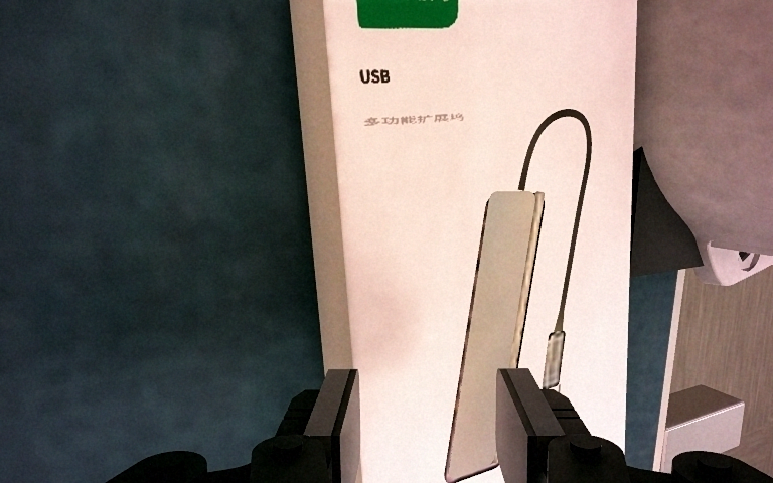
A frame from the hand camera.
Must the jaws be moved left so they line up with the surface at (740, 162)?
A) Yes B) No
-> B
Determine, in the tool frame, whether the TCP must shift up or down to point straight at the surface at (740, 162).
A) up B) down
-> A
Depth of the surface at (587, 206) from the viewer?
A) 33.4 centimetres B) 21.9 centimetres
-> B
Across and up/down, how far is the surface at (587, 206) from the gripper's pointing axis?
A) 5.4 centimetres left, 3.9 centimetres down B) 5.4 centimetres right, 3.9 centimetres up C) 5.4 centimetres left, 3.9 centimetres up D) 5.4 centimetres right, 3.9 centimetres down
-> B
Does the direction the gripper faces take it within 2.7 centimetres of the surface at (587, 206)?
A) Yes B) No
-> B
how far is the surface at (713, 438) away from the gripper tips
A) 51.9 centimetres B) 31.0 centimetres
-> B
